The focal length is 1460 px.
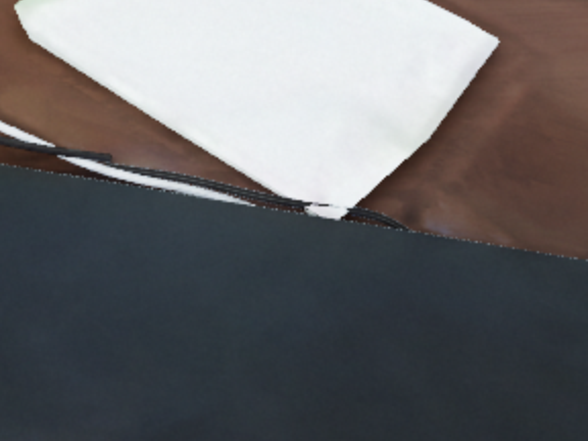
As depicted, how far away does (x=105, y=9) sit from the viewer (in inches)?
25.55

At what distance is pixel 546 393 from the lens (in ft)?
1.674

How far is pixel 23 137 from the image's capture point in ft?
1.981

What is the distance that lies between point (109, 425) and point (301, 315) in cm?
9.3

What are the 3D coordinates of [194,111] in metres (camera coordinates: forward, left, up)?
(0.621, 0.042, 0.046)

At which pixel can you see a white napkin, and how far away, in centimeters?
[366,92], 64.0 centimeters

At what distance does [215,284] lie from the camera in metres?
0.531

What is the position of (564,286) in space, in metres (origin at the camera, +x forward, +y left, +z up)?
(0.567, -0.105, -0.026)

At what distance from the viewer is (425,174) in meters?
0.627

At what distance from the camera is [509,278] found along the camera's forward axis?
1.855 feet

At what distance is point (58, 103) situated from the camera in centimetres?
62.2

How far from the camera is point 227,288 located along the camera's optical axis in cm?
53.0

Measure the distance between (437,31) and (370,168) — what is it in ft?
0.293
